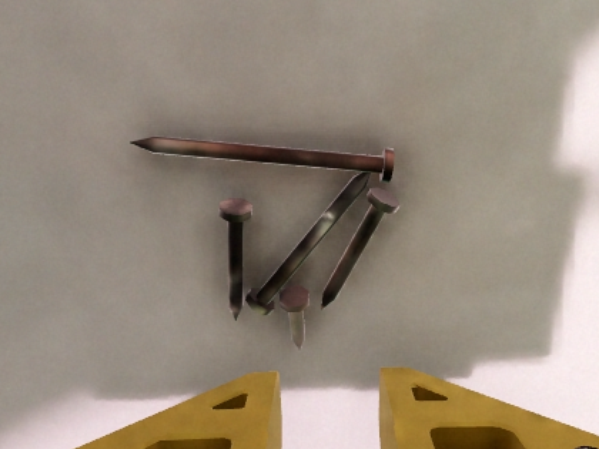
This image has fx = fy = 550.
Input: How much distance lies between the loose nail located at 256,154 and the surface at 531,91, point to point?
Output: approximately 0.048 metres
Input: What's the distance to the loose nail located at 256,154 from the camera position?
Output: approximately 0.091 metres
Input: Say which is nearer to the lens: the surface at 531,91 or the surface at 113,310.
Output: the surface at 531,91
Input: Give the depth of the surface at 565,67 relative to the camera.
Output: approximately 0.088 metres
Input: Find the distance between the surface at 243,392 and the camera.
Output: approximately 0.083 metres
